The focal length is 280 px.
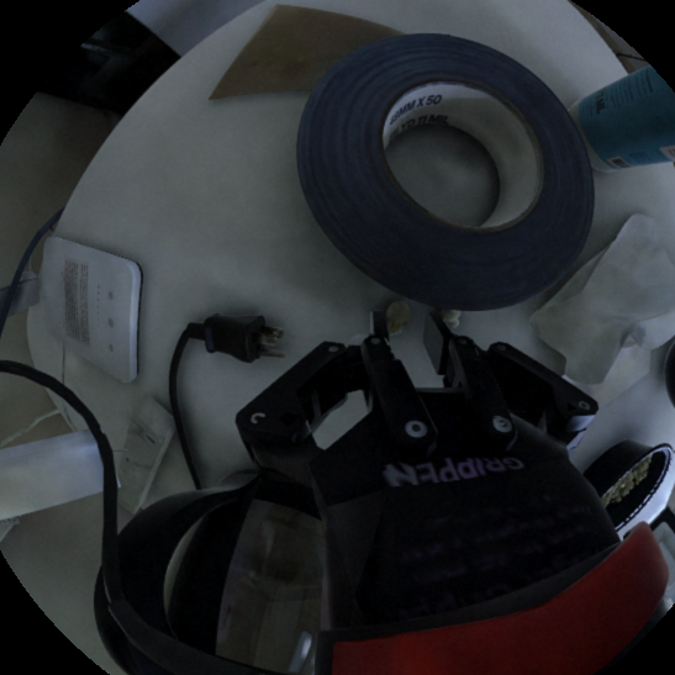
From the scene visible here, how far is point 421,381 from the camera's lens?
19.0 centimetres

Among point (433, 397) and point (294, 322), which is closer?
point (433, 397)

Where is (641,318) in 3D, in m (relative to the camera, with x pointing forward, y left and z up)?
(0.101, -0.188, 0.014)

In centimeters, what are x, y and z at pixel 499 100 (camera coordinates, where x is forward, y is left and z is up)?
(8.7, -7.6, 11.8)

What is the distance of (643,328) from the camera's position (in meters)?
0.10

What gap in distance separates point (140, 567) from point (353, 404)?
17.1 cm

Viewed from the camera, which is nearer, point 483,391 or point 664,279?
point 483,391

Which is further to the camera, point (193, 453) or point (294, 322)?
point (193, 453)

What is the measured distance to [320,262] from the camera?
172 millimetres

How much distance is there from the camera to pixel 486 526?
0.03m

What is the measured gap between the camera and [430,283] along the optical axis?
0.11m

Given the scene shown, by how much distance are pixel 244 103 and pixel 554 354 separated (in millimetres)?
294

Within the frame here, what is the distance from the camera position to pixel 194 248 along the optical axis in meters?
0.17

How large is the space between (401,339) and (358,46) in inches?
8.40

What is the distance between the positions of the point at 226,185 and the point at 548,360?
26.7 cm

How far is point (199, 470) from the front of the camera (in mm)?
242

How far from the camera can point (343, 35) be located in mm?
116
